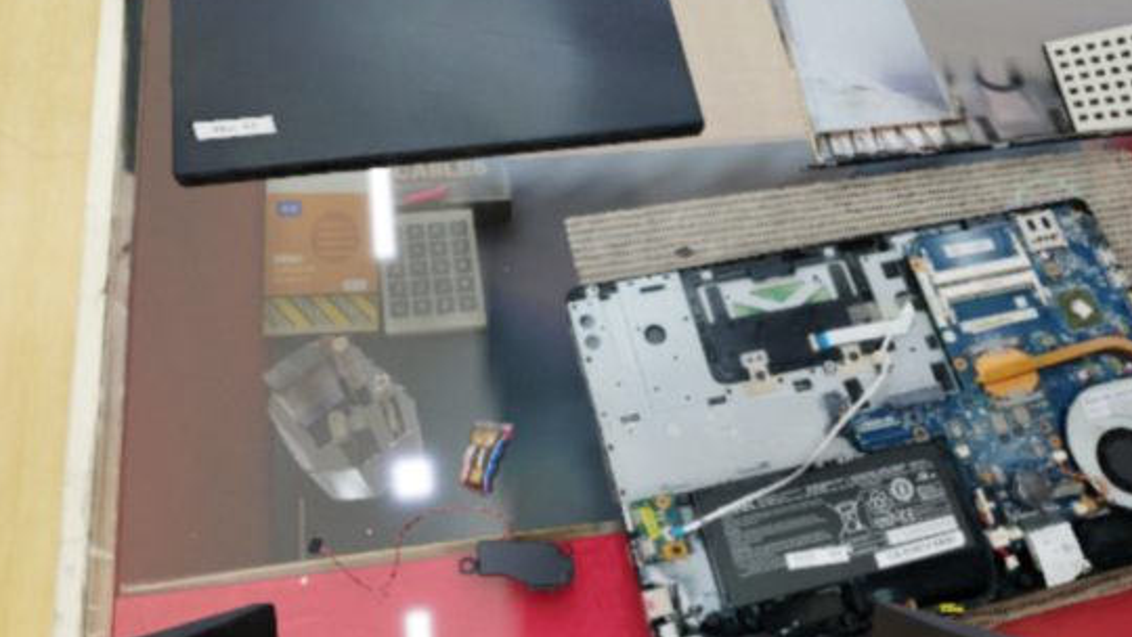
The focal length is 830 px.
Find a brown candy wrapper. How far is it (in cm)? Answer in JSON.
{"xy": [476, 457], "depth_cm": 48.1}
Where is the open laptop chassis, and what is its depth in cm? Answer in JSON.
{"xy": [711, 420], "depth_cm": 50.5}
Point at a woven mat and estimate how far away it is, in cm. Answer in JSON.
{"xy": [1074, 185], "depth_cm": 60.5}
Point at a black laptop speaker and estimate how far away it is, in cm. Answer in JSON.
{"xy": [531, 568], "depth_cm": 46.3}
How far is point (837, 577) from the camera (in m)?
0.465
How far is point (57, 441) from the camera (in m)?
1.324
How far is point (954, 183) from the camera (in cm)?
59.6
